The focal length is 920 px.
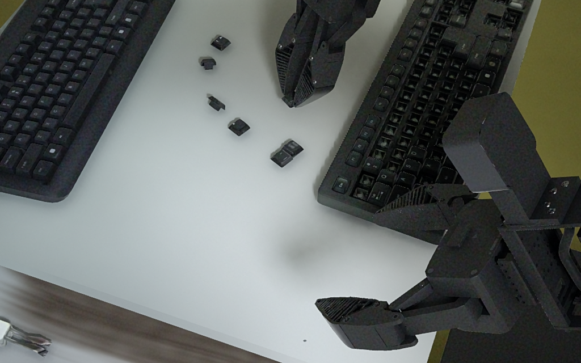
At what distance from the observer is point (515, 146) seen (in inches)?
21.88

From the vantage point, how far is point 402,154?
0.973 meters

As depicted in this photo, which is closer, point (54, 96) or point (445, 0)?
point (54, 96)

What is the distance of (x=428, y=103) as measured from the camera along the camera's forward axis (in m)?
1.017

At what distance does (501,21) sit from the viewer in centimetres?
110.5

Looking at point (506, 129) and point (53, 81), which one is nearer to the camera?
point (506, 129)

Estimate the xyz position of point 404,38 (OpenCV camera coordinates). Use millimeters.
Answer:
(133, -167, 1073)

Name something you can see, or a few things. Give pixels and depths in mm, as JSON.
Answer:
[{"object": "black keycap", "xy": [236, 125], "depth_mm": 1001}]

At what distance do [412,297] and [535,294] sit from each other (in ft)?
0.275

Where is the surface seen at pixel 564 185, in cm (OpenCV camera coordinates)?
(16.9, 0.2, 56.8)

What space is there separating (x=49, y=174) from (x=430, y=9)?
487 millimetres

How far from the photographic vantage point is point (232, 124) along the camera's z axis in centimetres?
100.2

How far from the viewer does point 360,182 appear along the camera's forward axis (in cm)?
94.1

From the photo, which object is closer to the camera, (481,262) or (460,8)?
(481,262)

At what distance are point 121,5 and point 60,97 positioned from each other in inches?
6.29

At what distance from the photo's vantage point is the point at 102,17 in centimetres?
108.1

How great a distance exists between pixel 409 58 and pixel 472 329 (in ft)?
1.581

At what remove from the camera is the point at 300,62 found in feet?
3.221
